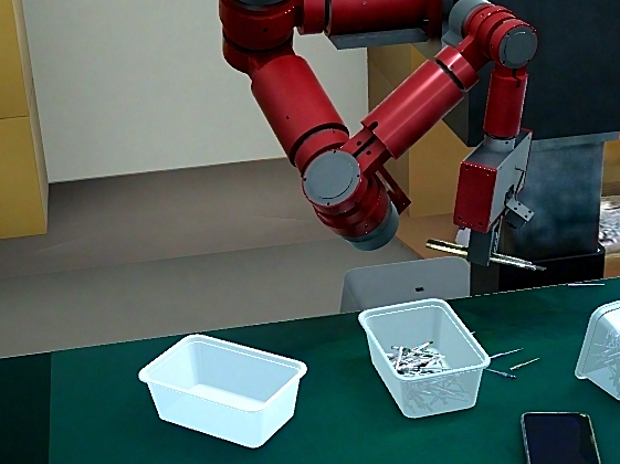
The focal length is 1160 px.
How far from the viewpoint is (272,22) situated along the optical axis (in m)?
1.505

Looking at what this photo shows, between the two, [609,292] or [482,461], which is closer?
[482,461]

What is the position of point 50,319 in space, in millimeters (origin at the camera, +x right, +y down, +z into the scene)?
(-722, 244, 3239)

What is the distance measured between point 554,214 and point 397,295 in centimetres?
68.4

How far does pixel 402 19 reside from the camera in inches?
60.75

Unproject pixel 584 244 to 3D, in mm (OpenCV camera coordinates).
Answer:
(404, 19, 1703)

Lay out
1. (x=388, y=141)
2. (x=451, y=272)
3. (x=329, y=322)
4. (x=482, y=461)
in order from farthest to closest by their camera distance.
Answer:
(x=451, y=272), (x=329, y=322), (x=388, y=141), (x=482, y=461)

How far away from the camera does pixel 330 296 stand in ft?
10.800

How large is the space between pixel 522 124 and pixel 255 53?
0.377m

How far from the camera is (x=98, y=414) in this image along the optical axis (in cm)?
138.6

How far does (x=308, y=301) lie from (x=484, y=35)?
1.968m

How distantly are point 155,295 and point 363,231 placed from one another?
6.529 feet

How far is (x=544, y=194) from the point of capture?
5.438 feet

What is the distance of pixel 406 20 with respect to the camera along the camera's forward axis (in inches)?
60.87

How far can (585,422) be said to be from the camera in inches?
51.54

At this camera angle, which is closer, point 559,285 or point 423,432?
point 423,432

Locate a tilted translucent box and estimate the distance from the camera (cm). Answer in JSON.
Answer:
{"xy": [618, 344], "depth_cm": 132.5}

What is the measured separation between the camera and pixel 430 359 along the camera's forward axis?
4.723 ft
